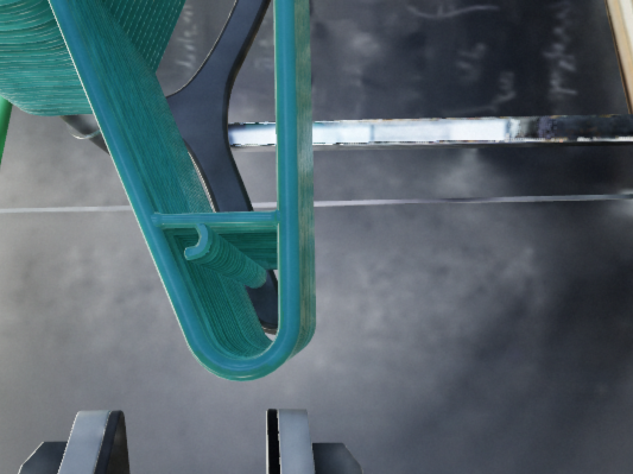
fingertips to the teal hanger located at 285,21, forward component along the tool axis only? Approximately 20.8 centimeters.
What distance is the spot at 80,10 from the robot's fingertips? About 26.5 centimeters straight-line.
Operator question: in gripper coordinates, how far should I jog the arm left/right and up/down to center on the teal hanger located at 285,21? Move the gripper 2.1 centimeters to the right and 1.8 centimeters up.
